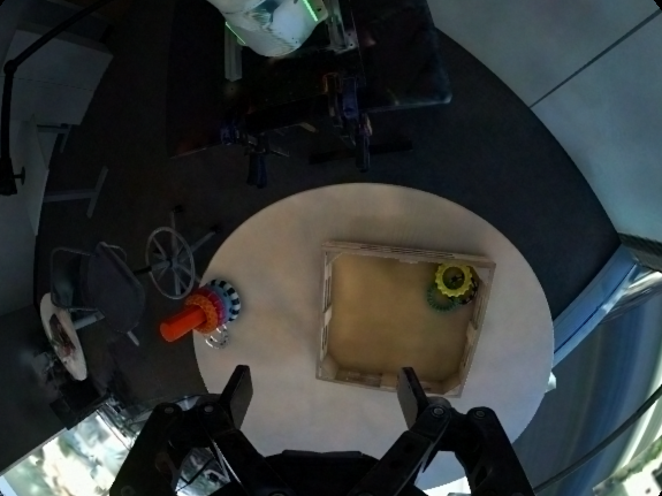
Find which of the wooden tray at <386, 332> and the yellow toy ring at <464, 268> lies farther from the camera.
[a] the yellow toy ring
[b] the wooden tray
b
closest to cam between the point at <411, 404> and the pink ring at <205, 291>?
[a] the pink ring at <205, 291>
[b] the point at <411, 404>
b
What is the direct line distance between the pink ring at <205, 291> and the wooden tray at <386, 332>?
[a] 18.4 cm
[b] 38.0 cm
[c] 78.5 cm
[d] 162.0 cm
b
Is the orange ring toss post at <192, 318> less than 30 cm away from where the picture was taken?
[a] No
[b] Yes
a
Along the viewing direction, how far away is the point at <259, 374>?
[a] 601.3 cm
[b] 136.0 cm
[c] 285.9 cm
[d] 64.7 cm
d
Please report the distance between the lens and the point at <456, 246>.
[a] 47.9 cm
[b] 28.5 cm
a
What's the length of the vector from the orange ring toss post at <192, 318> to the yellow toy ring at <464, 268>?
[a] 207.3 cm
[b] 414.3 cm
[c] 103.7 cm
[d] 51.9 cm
d
